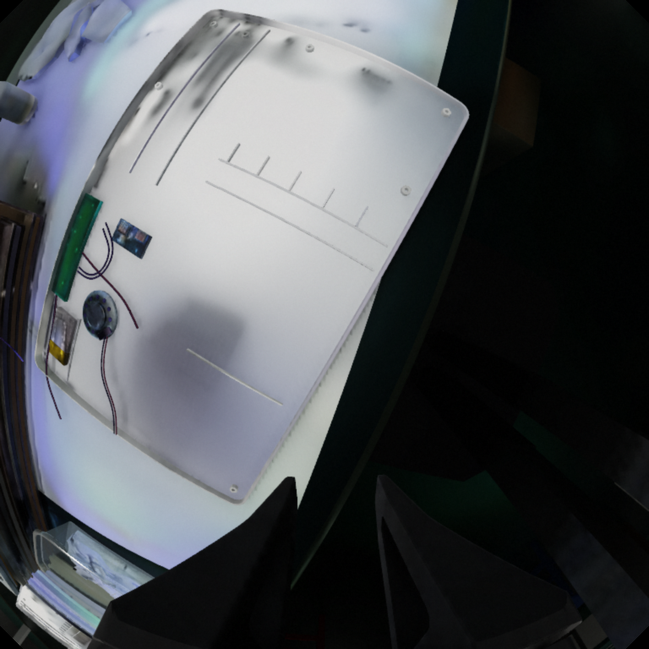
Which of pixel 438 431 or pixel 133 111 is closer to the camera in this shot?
pixel 133 111

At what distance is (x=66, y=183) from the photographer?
14.2 cm

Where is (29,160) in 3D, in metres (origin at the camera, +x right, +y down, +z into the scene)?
(-0.238, -0.132, 0.137)

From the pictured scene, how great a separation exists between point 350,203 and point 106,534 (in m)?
0.341

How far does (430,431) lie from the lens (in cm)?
71.1

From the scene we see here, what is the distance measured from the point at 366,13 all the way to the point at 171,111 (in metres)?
0.142

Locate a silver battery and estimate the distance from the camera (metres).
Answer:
[67,324], 0.148 metres

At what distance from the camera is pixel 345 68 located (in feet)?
0.428

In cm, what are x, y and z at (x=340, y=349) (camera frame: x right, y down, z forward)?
(0.8, 1.3, 15.7)

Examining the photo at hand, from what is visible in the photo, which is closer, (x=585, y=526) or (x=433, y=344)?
(x=585, y=526)

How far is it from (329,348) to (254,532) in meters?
0.105

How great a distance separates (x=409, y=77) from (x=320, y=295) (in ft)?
0.452

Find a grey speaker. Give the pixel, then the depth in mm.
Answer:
(95, 320), 147 mm

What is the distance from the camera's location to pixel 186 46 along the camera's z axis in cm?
12.6

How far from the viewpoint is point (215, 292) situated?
15.0cm

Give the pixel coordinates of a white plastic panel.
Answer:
(302, 160)

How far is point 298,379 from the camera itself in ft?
0.514

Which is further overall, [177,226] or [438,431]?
[438,431]

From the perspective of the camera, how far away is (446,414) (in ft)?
1.647

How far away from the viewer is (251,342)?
15.4cm
